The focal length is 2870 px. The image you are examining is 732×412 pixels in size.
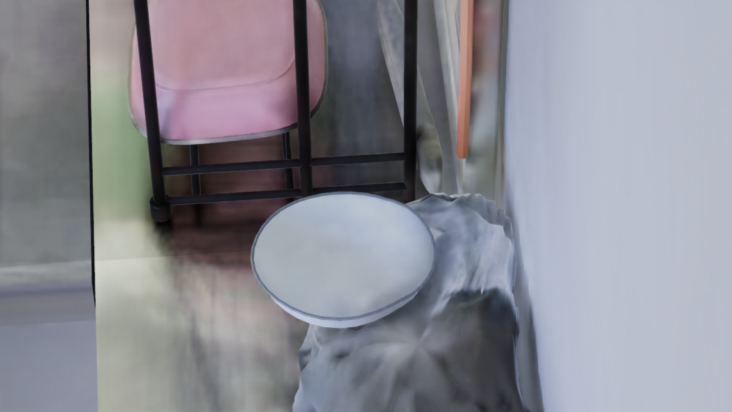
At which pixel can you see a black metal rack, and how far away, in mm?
[163,210], 1955 mm

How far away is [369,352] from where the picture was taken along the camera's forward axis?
177.4cm

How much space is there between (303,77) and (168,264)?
6.70 inches

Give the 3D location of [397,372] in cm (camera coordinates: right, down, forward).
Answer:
(2.0, 10.2, 176.4)

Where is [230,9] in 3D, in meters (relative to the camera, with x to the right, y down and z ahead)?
(-0.092, -0.133, 1.944)

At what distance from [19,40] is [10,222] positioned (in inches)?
6.72

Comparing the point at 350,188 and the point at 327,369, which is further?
the point at 350,188

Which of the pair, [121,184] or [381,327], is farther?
[121,184]

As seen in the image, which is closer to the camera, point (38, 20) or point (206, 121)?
point (206, 121)

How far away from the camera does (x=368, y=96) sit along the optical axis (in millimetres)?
2038

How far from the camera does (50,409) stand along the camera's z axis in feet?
6.80

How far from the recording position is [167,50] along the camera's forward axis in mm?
1926

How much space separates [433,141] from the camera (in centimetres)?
192.1

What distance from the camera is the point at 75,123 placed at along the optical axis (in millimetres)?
2024

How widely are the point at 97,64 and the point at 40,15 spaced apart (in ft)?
0.22

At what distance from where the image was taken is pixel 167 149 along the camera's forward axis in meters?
2.01

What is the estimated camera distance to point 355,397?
175.8 centimetres

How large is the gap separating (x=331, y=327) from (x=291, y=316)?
0.14 meters
